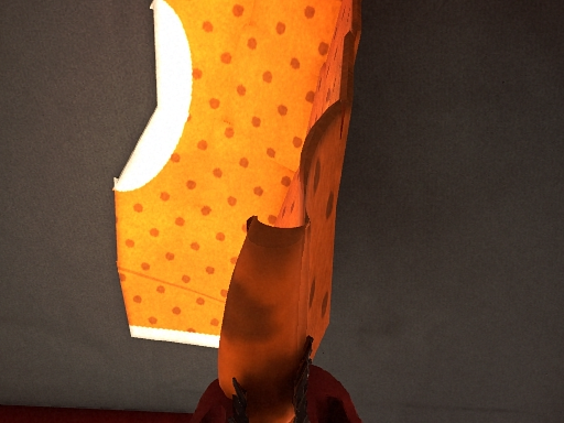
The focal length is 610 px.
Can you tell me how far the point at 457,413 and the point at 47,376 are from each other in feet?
1.321

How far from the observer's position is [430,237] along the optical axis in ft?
1.641

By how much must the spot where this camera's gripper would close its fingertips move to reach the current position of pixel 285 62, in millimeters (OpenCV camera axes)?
(5, -131, 305)

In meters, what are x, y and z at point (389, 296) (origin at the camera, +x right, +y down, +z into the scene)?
(0.094, 0.074, 0.529)

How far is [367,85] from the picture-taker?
44.9 centimetres

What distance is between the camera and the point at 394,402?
0.582m

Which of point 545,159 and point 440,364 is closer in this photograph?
point 545,159

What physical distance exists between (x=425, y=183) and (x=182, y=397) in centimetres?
32.0

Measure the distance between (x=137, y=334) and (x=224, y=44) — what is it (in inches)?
11.12

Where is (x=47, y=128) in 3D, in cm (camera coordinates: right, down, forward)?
(-18.7, -6.7, 48.6)

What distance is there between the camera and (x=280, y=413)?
11.0 centimetres

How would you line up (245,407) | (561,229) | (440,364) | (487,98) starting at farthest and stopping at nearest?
(440,364), (561,229), (487,98), (245,407)

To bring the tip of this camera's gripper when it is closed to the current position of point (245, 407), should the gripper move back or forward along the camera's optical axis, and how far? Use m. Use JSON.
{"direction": "back", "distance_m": 0.017}

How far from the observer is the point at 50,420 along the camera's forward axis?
1.984ft

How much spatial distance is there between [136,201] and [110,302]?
11.3cm

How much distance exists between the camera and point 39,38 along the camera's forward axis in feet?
1.489

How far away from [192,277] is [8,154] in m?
0.182

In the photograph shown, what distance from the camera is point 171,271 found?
1.739 ft

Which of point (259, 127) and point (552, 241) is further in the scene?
point (552, 241)

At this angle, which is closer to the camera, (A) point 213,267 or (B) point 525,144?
(B) point 525,144

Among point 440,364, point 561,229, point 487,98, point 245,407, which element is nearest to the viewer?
point 245,407

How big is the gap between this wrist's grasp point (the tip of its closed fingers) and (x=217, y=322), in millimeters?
444

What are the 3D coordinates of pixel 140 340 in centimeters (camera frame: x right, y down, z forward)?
(-13.4, 12.2, 57.4)

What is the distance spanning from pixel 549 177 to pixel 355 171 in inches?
5.86

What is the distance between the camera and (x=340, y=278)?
1.722ft

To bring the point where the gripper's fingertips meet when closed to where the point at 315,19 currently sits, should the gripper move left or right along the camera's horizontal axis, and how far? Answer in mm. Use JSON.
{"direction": "right", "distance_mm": 24}

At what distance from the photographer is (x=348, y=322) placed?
1.787ft
